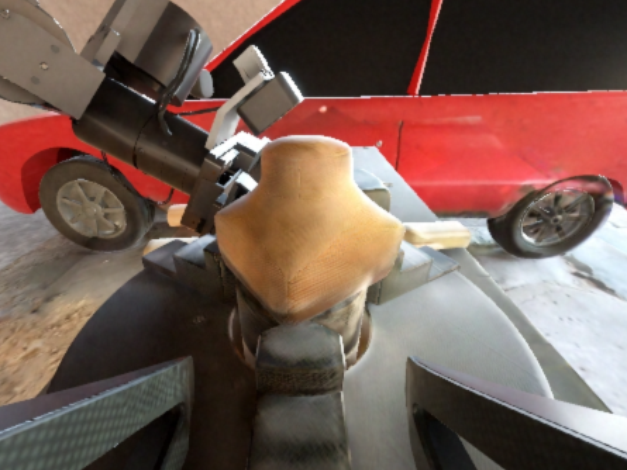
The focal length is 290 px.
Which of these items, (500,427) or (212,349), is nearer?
(500,427)

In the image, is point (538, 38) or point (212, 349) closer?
point (212, 349)

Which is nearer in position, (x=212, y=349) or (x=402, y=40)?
(x=212, y=349)

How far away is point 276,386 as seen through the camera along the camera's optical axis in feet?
0.248

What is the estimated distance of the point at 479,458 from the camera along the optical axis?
0.082m

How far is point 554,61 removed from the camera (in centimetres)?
131.0

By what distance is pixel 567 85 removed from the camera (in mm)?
1337

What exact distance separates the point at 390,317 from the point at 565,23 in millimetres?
1837

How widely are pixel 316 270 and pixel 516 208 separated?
6.365 ft

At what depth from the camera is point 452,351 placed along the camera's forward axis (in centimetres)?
11.1

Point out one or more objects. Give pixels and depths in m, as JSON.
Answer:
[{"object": "orange wooden block", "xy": [310, 199], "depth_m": 0.083}]

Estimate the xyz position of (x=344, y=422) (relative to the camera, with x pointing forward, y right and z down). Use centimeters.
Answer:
(7.2, 0.7, 4.7)

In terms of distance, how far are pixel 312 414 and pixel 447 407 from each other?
3.3cm

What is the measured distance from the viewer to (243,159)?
9.48 inches

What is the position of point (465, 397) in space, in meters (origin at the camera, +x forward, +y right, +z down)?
(0.051, 0.026, 0.028)

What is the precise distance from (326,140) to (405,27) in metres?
1.534

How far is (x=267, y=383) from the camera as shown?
0.076 metres

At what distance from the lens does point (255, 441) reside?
0.068 metres
